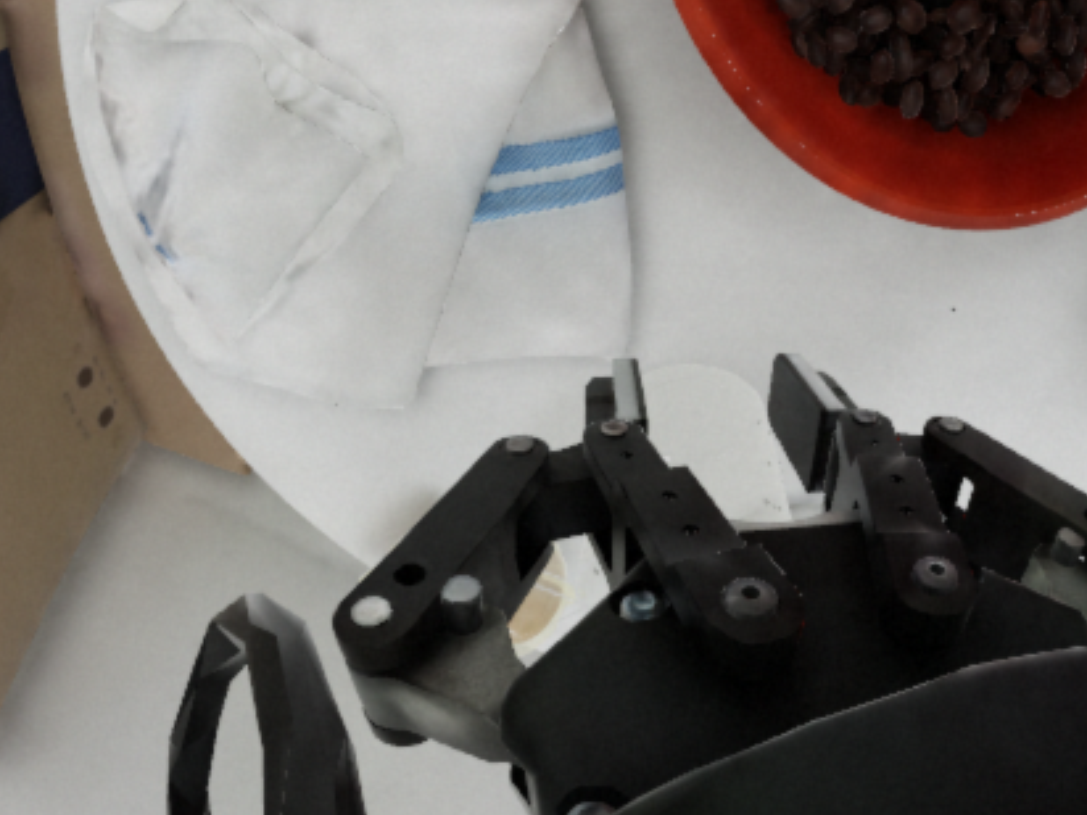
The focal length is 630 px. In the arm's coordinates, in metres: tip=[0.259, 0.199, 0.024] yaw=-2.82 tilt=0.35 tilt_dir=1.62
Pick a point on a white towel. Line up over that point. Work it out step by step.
White towel: at (331, 162)
Where the gripper would land: (692, 255)
Gap right in the picture ~ -0.123 m
Gap up in the picture ~ 0.038 m
Picture right, in the arm's axes = (cos(yaw), sin(yaw)) = (cos(-2.82), sin(-2.82)) = (-0.949, -0.316)
Picture up, in the arm's axes = (-sin(yaw), cos(yaw)) = (0.316, -0.949)
Move = gap right * picture right + gap up * picture up = -0.123 * (-0.949, -0.316) + 0.038 * (0.316, -0.949) = (0.129, 0.003) m
New position = tip + move = (0.259, 0.199) + (0.129, 0.003) = (0.388, 0.202) m
Length of the move = sqrt(0.129**2 + 0.003**2) = 0.129 m
Lined up before the move (within 0.02 m)? 0.129 >= 0.02, so no
